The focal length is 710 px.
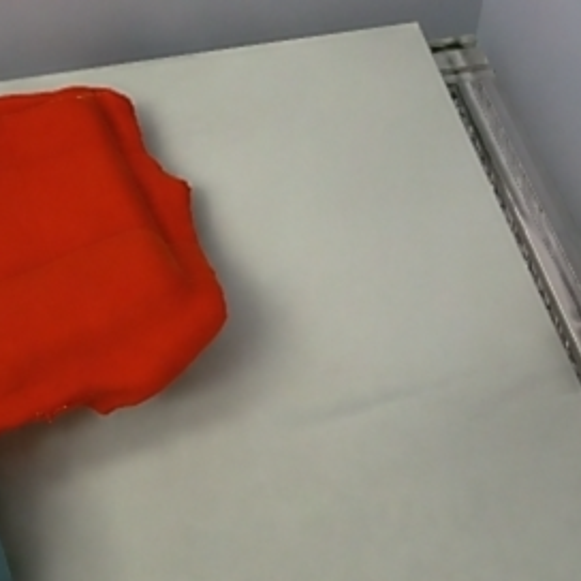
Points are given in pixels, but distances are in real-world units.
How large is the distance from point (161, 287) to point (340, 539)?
160mm

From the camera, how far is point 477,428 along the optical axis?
0.405 metres

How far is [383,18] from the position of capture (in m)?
0.625

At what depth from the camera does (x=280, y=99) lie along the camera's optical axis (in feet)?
1.815

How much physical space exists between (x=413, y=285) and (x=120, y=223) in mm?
187

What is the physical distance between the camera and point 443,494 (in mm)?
386

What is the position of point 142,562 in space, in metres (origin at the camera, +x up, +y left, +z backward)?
(-0.139, 0.076, -0.375)

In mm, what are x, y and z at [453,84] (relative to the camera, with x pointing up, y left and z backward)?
(173, -137, -585)

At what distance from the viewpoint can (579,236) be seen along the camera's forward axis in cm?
53.1

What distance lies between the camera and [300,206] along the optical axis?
1.625 feet

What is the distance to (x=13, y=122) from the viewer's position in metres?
0.476

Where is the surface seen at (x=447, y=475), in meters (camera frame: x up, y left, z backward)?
(-0.099, -0.085, -0.392)

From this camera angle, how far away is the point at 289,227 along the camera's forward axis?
19.12 inches

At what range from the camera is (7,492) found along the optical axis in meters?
0.398

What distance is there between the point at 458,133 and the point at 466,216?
0.259ft

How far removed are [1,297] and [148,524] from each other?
14.4cm

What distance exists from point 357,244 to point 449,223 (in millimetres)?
65

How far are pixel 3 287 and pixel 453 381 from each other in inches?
10.32
